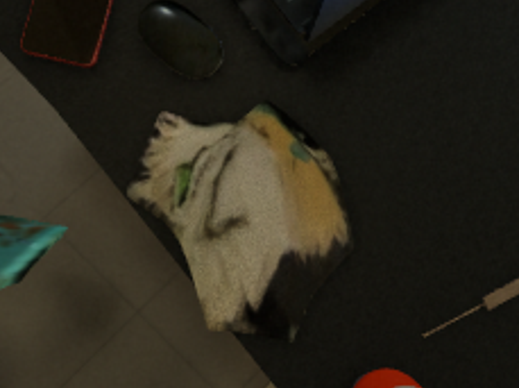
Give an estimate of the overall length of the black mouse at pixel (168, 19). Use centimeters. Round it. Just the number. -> 10
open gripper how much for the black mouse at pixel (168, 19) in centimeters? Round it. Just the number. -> 6
